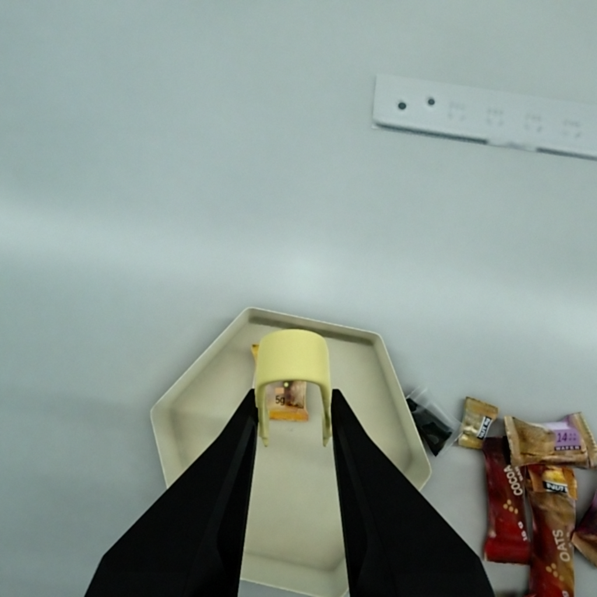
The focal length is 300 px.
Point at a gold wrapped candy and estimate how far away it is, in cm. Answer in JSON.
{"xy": [473, 434], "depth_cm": 25.8}
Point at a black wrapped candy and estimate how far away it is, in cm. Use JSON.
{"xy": [432, 425], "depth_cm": 25.5}
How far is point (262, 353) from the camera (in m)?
0.08
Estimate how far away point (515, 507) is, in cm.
24.4
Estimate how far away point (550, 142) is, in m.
0.33
